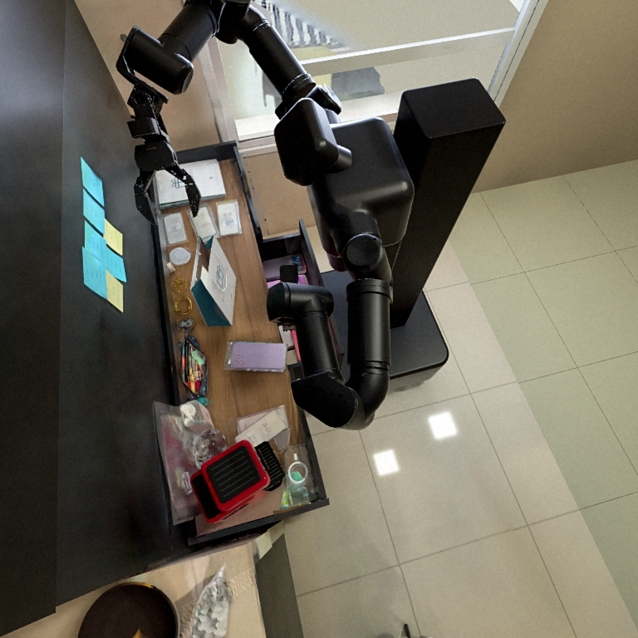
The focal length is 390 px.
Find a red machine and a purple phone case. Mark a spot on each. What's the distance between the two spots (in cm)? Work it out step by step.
Red machine: pixel (255, 468), depth ≈ 81.8 cm
Purple phone case: pixel (235, 360), depth ≈ 117.4 cm
Gap across the image ≈ 22.5 cm
Depth gap = 117.4 − 81.8 = 35.6 cm
Total distance = √(gap across the image² + depth gap²) = √(22.5² + 35.6²) = 42.1 cm
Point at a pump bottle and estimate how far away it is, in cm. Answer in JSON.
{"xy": [193, 418], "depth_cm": 98.6}
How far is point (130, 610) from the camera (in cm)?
73.4
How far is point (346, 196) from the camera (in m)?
0.812
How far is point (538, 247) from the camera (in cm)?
226.0
